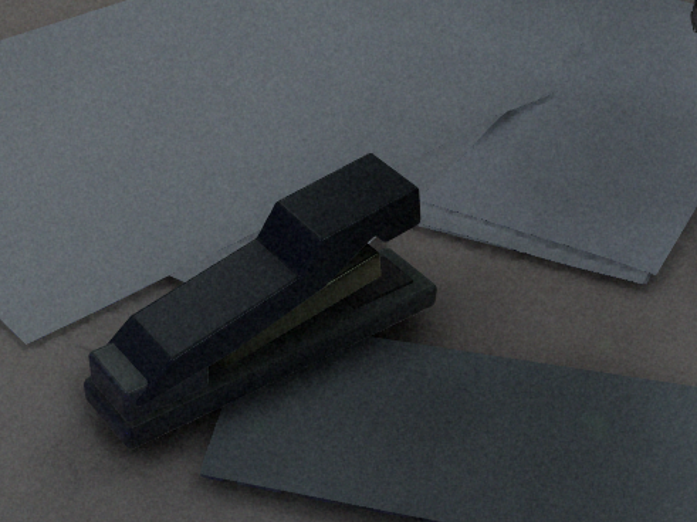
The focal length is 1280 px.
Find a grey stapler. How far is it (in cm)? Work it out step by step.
Location: (247, 348)
Edges: (84, 387), (421, 219)
Apparent size = √((421 − 84)² + (387 − 219)²) = 377 px
True size ≈ 13.1 cm
Depth = focal length × true size ÷ apparent size = 1280 × 13.1 ÷ 377 = 44.5 cm
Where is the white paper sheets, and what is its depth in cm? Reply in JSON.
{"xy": [313, 80], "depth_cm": 62.2}
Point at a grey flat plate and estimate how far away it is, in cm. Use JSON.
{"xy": [440, 437], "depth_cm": 44.0}
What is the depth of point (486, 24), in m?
0.683
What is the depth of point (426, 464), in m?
0.430
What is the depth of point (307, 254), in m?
0.434
